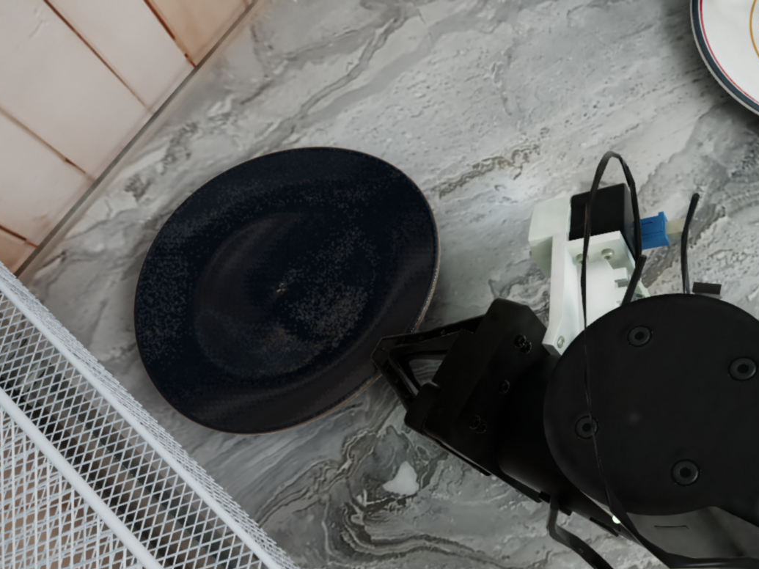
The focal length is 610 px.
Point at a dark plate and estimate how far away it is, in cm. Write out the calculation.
Location: (313, 238)
Edges: (149, 377), (424, 194)
Size in the image = sqrt((424 - 149)^2 + (377 - 194)^2) = 330 px
Physical size: about 20.1 cm
Depth = focal length * physical size / size in the image = 610 * 20.1 / 330 = 37.2 cm
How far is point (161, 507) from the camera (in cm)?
41.1
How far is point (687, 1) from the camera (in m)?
0.400
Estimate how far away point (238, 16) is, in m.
0.485
